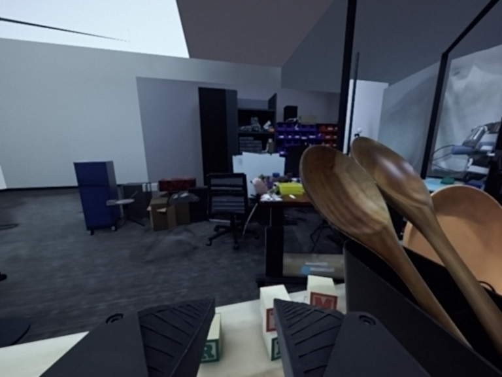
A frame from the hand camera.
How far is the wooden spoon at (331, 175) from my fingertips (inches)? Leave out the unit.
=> 4.6
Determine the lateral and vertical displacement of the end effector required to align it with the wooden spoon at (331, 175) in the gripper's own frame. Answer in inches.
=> right by 2.8, then up by 3.5
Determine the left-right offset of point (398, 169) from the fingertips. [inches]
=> right by 6.3
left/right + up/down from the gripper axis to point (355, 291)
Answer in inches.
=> right by 3.9, then down by 0.5
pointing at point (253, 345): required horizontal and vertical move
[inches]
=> right by 0.3, then down by 4.0
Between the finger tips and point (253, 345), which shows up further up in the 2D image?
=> the finger tips
